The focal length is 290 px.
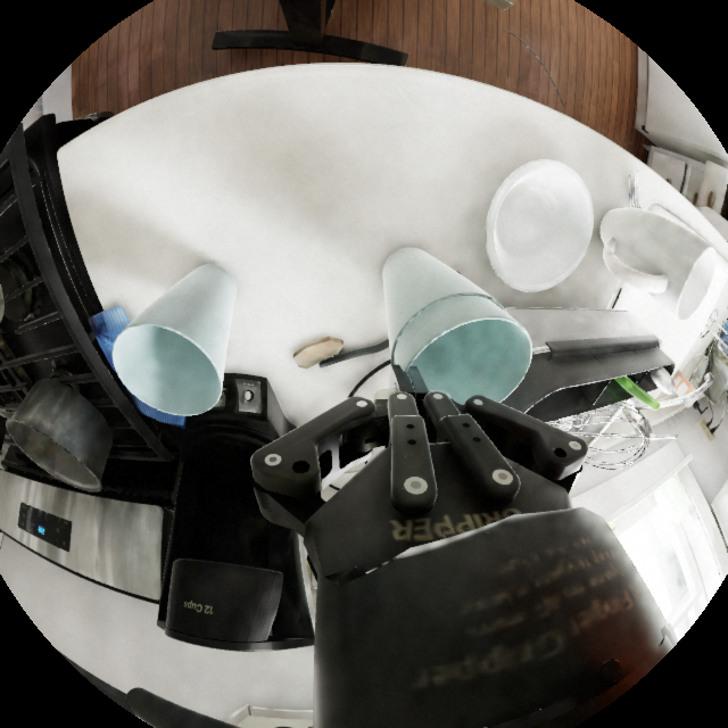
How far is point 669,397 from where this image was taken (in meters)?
0.706

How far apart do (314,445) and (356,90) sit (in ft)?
0.837

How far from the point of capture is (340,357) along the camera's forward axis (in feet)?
1.105

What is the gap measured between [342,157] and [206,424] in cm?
33.0

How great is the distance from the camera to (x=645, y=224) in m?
0.175

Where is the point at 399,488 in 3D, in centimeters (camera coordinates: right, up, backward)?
(0.9, -3.0, -6.5)

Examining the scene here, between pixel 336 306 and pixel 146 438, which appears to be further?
pixel 146 438

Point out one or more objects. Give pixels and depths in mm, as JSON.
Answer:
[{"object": "silver saucepan", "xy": [63, 420], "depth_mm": 229}, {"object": "pale teal cup", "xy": [415, 281], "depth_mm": 189}, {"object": "stove grate", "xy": [76, 334], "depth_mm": 217}, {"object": "dish rack", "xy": [606, 325], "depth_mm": 243}, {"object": "white bowl", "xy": [553, 220], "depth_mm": 242}, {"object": "white mug", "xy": [673, 257], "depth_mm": 147}]

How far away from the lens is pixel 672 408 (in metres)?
0.668

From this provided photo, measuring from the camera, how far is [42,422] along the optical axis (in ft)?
0.654

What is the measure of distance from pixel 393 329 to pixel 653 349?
343 mm

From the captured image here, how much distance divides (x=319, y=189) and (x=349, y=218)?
0.129 ft

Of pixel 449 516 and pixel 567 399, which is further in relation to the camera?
pixel 567 399

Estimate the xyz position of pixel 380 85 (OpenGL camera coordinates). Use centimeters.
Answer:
(1.3, 22.5, -15.7)

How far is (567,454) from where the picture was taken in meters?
0.081

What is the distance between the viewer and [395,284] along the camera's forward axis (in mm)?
212

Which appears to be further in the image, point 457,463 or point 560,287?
point 560,287

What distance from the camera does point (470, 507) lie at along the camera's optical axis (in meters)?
0.066
